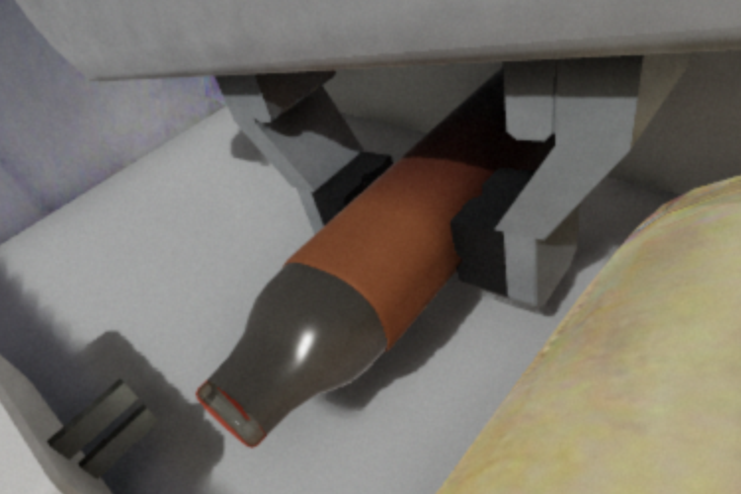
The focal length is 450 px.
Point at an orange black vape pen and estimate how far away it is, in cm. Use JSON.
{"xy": [305, 338], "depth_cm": 6.8}
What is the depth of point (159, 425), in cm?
10.4
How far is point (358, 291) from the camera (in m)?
0.07
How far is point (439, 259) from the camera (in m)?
0.08
